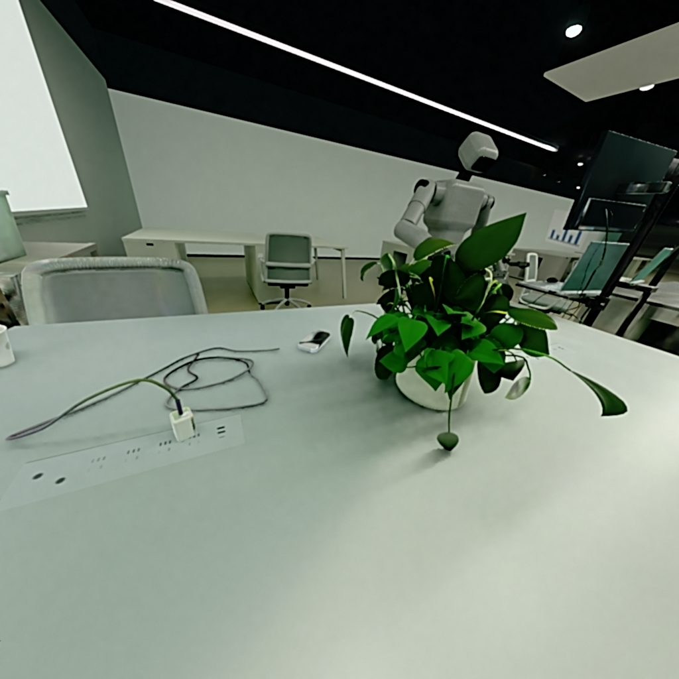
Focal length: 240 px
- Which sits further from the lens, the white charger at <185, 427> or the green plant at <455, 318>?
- The green plant
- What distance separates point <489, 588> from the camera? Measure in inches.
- About 11 inches
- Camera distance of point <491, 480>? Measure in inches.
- About 16 inches
